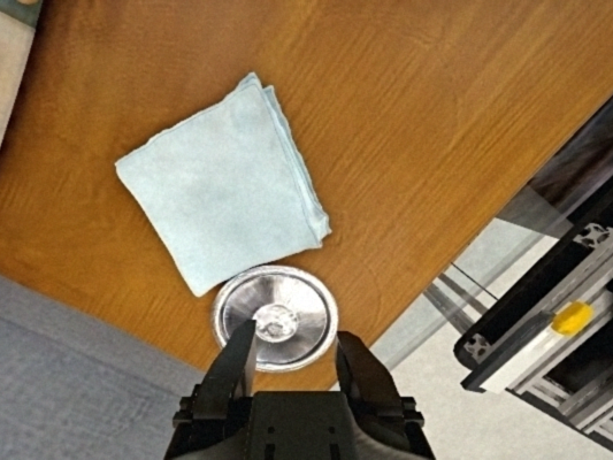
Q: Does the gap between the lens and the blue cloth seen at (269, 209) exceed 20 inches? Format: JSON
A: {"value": false}
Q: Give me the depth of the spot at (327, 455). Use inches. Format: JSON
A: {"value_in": 2.5}
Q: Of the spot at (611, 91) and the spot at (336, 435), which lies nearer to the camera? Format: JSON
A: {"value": "spot at (336, 435)"}
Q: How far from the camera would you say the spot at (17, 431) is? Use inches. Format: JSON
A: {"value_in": 7.1}
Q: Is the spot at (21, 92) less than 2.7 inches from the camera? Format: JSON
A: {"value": false}
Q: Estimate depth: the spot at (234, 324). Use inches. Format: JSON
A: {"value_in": 8.0}
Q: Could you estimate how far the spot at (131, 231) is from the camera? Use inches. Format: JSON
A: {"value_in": 6.8}
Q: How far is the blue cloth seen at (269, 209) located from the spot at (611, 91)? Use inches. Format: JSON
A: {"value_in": 8.8}
